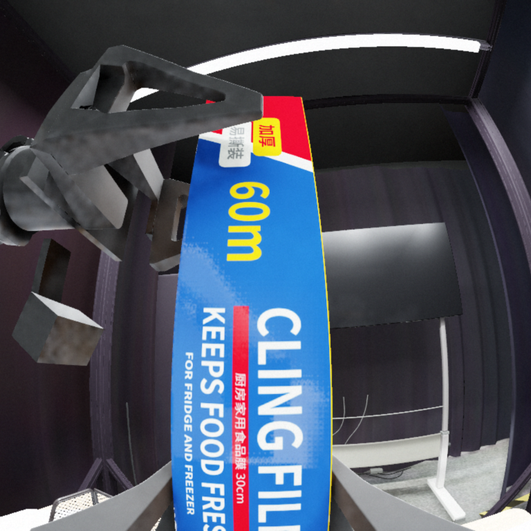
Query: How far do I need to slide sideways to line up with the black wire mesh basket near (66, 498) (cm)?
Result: Left by 16.7 cm.
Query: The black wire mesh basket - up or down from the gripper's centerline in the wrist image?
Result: Down.
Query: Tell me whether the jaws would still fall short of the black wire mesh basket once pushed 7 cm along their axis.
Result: No.
